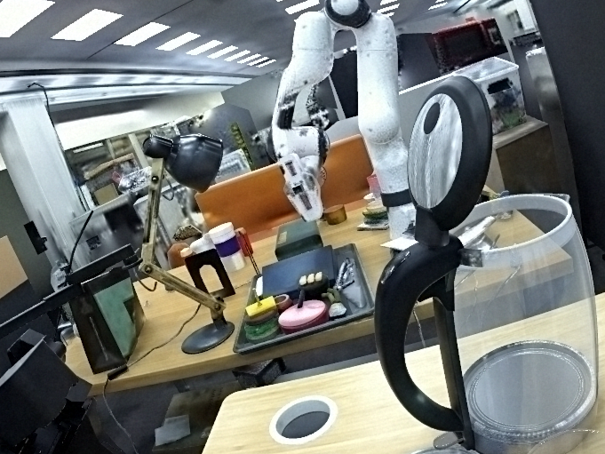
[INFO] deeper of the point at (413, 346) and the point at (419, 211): The point at (413, 346)
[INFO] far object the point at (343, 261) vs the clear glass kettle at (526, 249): The point at (343, 261)
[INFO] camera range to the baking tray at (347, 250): 52.3 inches
